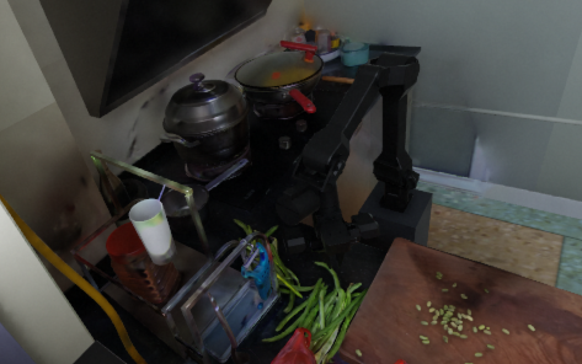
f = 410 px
Distance from camera: which is greater, the metal rack seen at (192, 283) or the yellow hose seen at (70, 274)? Answer in a sentence.
Answer:
The metal rack is the farther one.
Which is nearer to us in this shot, the spot at (94, 210) or the domed steamer lid seen at (203, 98)? Answer in a sentence.
Answer:
Pretty sure it's the spot at (94, 210).
From where this photo was taken, how far away is the spot at (100, 60)? Answer in a sentence.
Answer:
I'd say 932 mm.
What's the distance between the domed steamer lid seen at (203, 98) and the spot at (528, 344)? Tell me briefly.
Answer:
Around 889 mm.
The spot at (225, 91) and the glass frying pan lid seen at (282, 74): distance? Tell me briefly.
Answer:
Around 306 mm.
